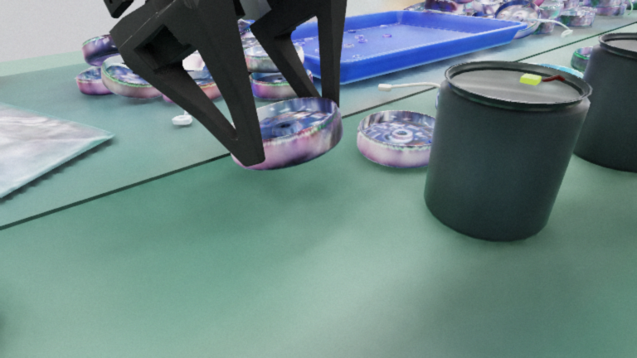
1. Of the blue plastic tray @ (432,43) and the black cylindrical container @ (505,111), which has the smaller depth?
the black cylindrical container
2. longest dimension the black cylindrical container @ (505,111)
9.8 cm
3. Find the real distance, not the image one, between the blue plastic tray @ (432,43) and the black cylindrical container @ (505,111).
31.1 cm
